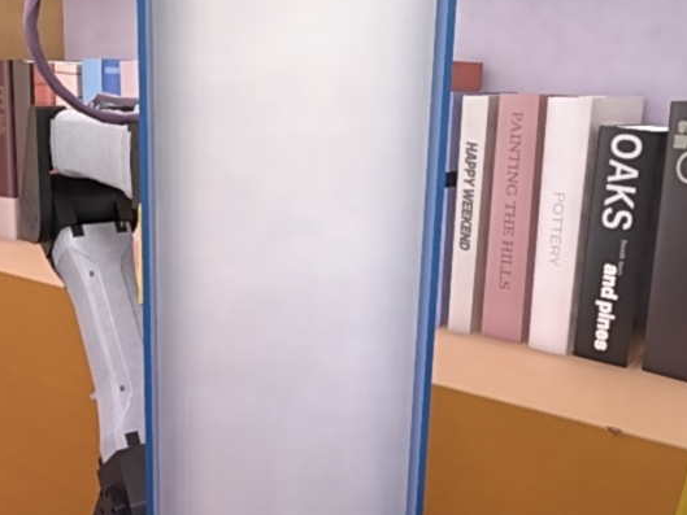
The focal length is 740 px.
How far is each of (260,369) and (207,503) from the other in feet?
0.076

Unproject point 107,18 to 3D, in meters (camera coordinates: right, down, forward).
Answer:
(-0.377, -0.382, 1.134)

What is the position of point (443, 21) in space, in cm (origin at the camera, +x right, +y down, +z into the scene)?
(1.3, -3.0, 9.4)

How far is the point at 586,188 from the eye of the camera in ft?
2.252

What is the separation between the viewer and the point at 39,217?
60.4cm

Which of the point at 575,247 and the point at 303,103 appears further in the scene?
the point at 575,247

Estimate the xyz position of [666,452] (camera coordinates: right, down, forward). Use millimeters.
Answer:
(227, 137, 561)

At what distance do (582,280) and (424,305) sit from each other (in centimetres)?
62.9

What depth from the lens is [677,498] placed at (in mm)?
564

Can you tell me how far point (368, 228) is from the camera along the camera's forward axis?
0.343 feet

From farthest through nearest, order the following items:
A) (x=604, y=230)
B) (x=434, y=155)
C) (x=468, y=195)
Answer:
(x=468, y=195) → (x=604, y=230) → (x=434, y=155)

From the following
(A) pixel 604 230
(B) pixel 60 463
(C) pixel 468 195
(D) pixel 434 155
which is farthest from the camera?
(B) pixel 60 463

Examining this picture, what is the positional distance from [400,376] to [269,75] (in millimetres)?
47

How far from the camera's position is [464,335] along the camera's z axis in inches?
29.83

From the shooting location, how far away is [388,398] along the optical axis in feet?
0.364

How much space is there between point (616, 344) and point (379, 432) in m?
0.627

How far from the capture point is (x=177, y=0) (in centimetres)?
9.4

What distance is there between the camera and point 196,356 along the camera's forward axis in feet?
0.350

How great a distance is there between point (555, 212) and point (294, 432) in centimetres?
62.0

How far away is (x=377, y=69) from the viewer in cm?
9.9

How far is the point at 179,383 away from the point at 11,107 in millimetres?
1050

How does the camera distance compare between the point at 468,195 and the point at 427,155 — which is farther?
the point at 468,195

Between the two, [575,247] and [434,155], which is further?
[575,247]
